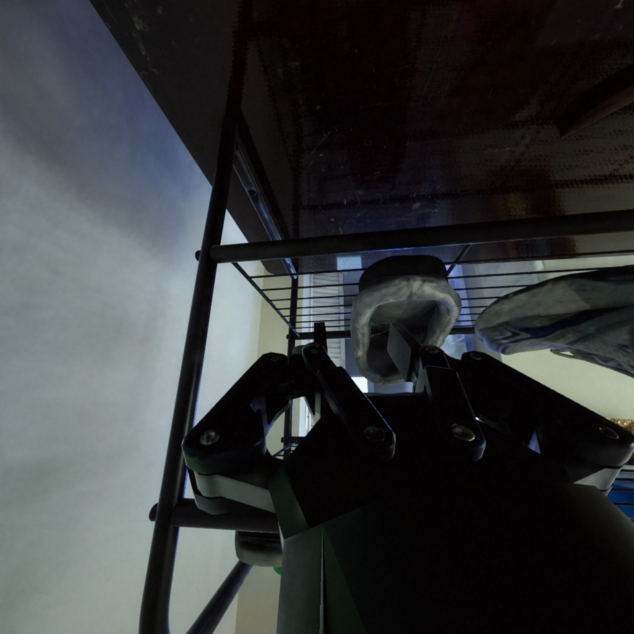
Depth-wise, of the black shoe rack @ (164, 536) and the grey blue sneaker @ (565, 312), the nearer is the black shoe rack.
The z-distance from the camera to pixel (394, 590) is 3.3 cm.
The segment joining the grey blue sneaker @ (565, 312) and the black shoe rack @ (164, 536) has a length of 33.2 cm.
